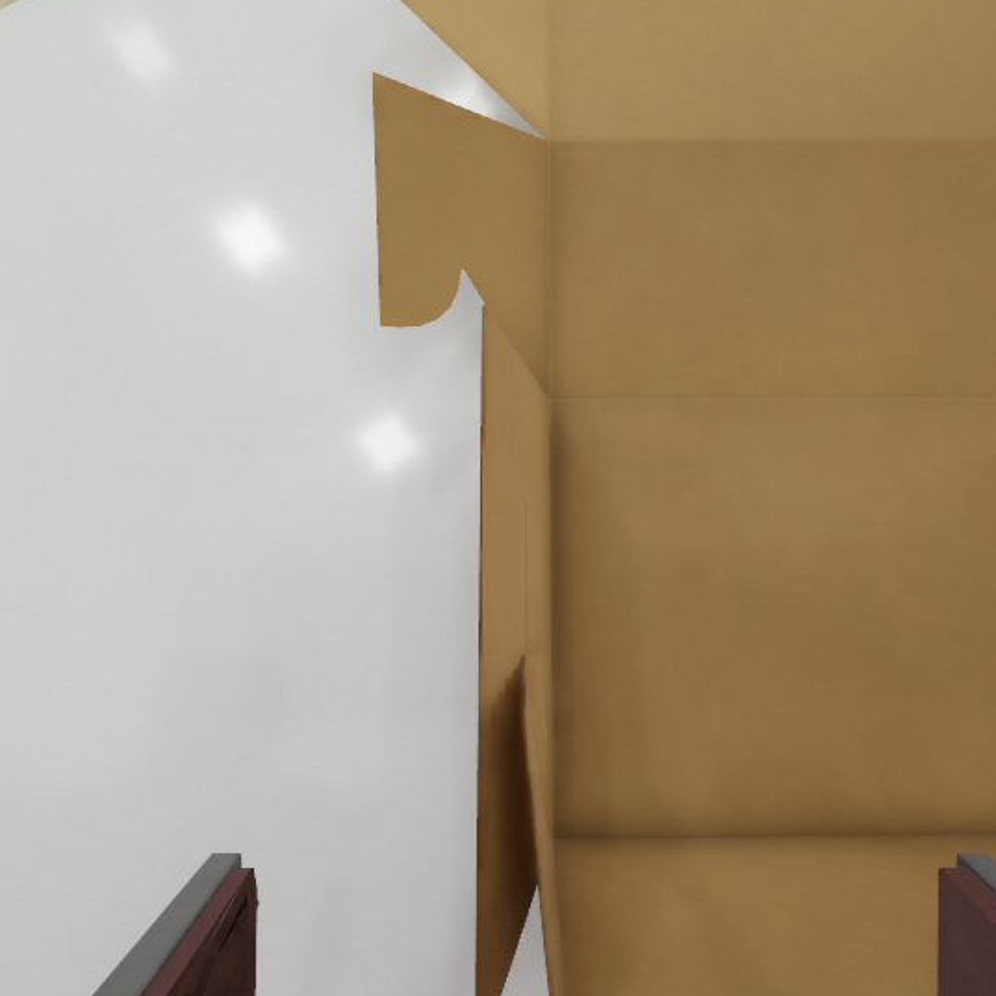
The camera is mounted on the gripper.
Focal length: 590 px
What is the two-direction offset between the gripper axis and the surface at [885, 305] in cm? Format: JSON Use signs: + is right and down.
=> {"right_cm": 10.0, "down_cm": -10.0}
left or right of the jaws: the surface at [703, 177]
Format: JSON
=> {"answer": "right"}
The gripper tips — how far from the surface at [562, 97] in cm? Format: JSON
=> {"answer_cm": 19.1}
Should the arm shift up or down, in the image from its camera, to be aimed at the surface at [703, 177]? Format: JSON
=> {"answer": "up"}
